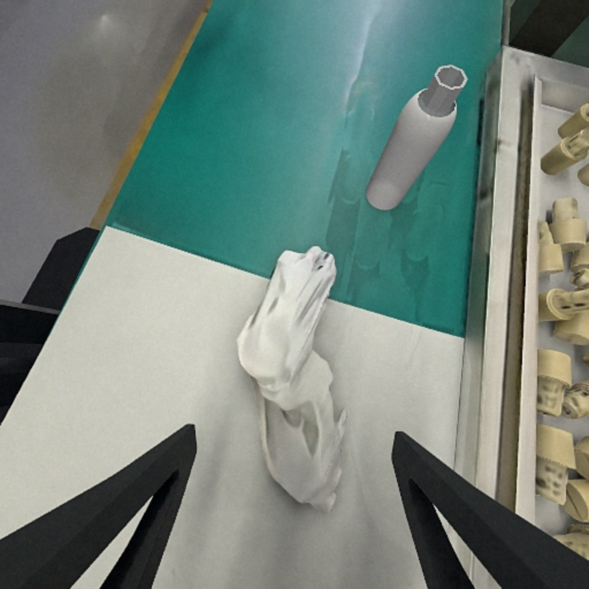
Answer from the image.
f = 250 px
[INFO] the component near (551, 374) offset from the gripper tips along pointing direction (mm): 58
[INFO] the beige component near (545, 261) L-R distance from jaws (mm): right by 177
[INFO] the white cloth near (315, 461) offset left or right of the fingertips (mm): right by 12
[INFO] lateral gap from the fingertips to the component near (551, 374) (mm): right by 160
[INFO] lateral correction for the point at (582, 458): right
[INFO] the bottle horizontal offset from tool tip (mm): right by 70
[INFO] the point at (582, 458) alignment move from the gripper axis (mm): right by 174, down by 52
